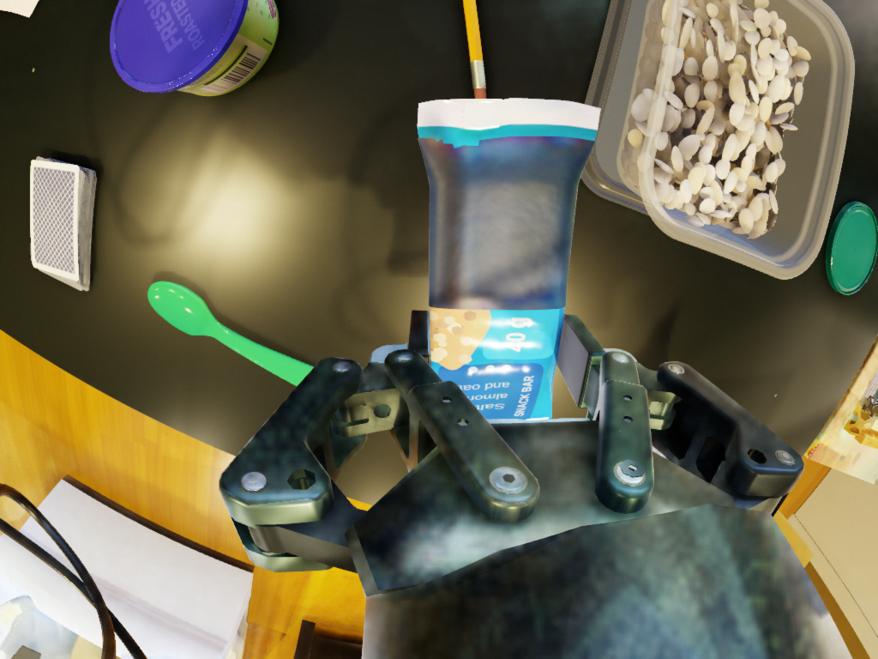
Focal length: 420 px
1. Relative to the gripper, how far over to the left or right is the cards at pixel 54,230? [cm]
31.8 centimetres to the left.
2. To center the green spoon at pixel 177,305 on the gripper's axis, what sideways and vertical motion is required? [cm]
21.1 centimetres to the left, 2.4 centimetres down.
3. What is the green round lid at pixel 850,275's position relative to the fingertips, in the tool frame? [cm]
36.2 centimetres to the right, 0.9 centimetres up, 9.1 centimetres forward.
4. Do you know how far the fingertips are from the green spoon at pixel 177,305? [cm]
23.4 centimetres.
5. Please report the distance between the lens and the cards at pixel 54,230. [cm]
22.6 centimetres.
